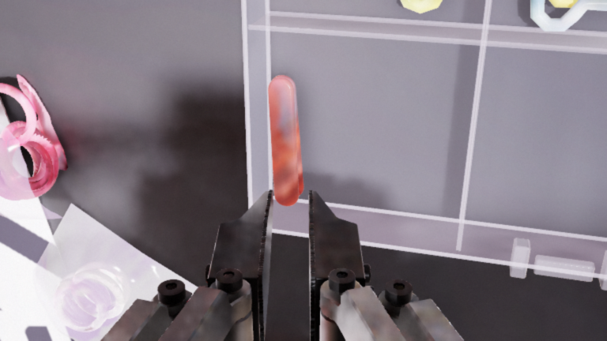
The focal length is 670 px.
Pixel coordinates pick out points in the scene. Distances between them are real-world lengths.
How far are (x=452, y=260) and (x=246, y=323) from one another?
0.10 m

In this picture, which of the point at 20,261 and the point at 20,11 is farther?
the point at 20,261

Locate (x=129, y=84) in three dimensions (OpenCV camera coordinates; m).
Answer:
(-0.063, -0.031, 0.241)

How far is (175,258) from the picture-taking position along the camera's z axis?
10.64 inches

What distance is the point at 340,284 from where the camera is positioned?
15.2 centimetres

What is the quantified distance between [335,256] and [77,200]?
0.464 ft

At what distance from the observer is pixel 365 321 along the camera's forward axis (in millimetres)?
134

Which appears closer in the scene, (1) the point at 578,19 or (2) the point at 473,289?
(1) the point at 578,19

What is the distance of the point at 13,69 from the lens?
251mm

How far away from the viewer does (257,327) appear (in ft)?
0.55

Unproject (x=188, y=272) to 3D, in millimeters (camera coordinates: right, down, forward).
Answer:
(-47, 41, 272)

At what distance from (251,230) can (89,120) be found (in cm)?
10.3

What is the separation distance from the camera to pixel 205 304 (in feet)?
0.46

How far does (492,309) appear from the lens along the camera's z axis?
24.3 cm

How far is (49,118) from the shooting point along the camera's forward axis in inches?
10.02

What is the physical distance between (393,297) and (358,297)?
11mm

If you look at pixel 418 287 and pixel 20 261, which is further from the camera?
pixel 20 261
